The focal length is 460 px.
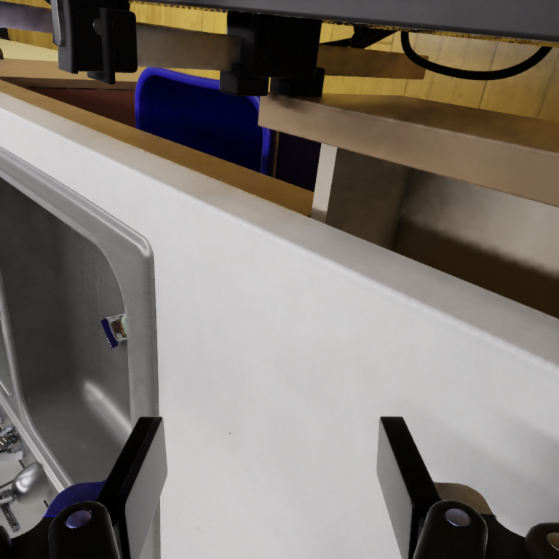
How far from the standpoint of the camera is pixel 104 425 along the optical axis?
0.740m

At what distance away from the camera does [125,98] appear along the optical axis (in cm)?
114.3

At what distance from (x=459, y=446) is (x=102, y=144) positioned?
317 mm

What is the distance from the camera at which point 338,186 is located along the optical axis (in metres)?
0.283

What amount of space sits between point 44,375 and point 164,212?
0.583 m

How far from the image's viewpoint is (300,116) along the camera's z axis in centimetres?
24.6

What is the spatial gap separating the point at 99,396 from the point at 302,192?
562 mm

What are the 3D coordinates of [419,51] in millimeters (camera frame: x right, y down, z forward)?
(305, -497, 1006)

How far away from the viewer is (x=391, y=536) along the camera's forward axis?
0.217 metres

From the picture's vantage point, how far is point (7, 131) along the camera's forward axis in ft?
1.451

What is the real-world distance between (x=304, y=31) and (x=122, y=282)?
0.681ft

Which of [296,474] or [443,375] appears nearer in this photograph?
[443,375]

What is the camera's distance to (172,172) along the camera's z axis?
302 mm

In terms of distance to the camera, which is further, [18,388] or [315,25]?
[18,388]

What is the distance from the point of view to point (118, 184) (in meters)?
0.316

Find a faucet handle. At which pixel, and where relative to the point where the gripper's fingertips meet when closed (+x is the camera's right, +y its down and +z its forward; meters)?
[6, 511], offset (-0.382, 0.278, 0.502)

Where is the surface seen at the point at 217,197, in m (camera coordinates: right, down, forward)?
(-0.036, -0.047, 0.265)

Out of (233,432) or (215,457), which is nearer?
(233,432)
